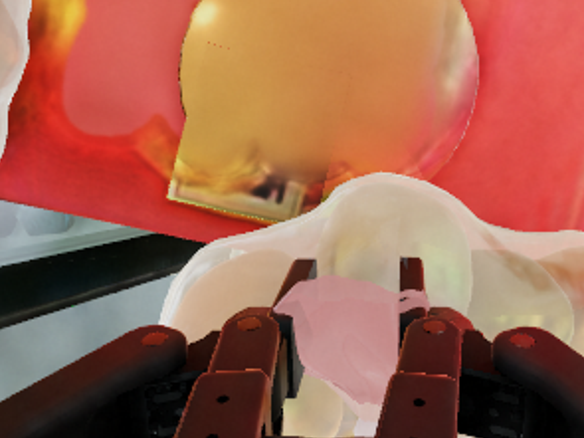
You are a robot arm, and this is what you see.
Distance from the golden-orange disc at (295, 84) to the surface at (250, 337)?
19.9 cm

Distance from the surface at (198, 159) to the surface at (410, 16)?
13.8 cm

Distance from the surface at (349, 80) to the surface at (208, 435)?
23.2 cm

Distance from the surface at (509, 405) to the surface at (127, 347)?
7.8 cm

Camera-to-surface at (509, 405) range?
10.7 cm

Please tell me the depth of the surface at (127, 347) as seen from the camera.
12.1 cm

